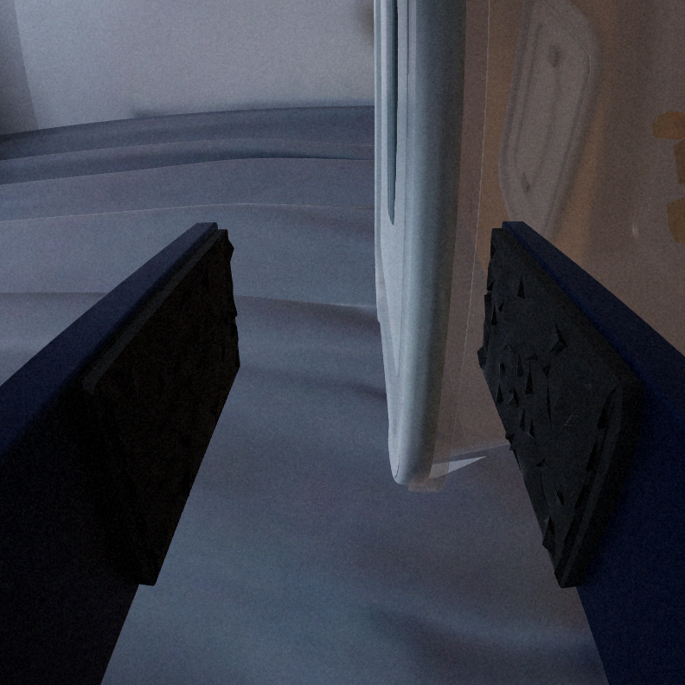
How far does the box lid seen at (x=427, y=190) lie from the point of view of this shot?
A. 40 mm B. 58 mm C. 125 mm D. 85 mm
C
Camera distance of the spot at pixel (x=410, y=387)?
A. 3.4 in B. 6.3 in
B
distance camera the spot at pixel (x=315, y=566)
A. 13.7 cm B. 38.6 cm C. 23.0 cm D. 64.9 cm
B
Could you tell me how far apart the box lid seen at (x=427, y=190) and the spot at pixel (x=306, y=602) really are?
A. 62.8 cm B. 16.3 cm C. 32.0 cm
C
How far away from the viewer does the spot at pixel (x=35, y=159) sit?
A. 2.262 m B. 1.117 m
B
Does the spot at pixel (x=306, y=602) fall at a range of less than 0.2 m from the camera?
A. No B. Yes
A
